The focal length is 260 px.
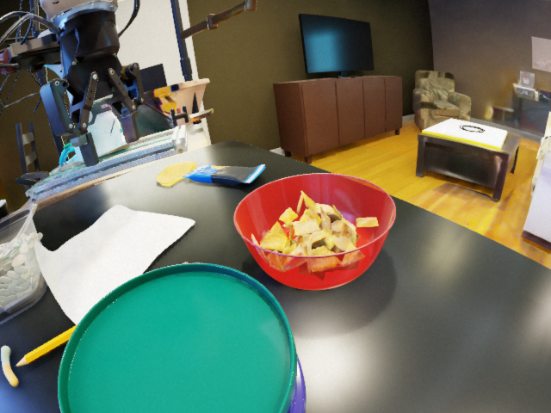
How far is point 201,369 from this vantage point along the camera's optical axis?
68 millimetres

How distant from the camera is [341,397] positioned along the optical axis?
0.348 feet

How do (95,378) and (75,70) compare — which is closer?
(95,378)

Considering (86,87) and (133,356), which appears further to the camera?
(86,87)

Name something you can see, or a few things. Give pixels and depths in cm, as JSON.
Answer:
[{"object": "pencil", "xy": [61, 337], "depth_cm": 13.3}, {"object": "snack packet", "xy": [237, 175], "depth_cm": 35.3}, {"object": "flat square chip", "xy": [310, 224], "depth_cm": 20.8}, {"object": "white napkin", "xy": [118, 255], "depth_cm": 23.8}]

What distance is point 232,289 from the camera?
99 millimetres

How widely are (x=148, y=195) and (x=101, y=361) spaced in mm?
344

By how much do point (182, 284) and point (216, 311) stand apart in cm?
2.4

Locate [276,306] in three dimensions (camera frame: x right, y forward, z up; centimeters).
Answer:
(0.0, 8.5, -3.4)

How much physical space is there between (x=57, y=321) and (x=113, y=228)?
0.149m

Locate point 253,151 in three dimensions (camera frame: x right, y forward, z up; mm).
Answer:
(-43, 503, 109)

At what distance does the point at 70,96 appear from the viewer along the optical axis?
0.487 meters

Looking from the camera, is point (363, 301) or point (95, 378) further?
point (363, 301)

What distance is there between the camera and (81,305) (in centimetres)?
17.3

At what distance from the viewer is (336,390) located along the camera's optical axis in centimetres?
11.0

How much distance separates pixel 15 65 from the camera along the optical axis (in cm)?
15.6

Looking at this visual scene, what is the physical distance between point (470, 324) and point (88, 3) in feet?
1.382

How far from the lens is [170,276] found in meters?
0.109
